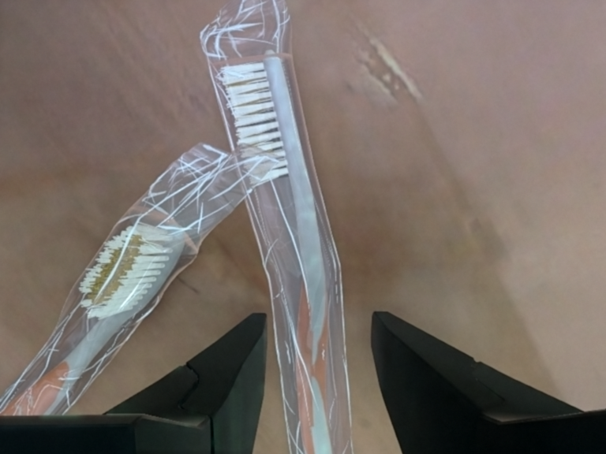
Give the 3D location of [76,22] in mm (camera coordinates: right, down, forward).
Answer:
(-59, -53, 98)

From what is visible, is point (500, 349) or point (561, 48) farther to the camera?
point (500, 349)

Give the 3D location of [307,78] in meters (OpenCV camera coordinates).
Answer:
(0.001, -0.040, 0.103)

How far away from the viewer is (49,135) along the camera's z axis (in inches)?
4.16

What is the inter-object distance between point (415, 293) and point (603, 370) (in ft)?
0.24

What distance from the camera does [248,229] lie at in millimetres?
114

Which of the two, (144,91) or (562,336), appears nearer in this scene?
(144,91)

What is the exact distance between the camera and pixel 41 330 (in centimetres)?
12.1

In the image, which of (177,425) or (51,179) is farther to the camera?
(51,179)

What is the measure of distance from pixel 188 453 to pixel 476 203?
100 mm

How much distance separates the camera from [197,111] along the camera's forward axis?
4.12 inches

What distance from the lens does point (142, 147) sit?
0.11 metres

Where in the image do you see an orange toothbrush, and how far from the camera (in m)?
[100,296], 0.094 m

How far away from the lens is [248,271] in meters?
0.12

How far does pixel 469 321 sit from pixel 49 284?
13.3cm

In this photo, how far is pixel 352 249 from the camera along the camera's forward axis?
0.380 ft

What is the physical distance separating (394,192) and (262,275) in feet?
0.15

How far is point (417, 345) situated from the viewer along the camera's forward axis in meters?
0.08
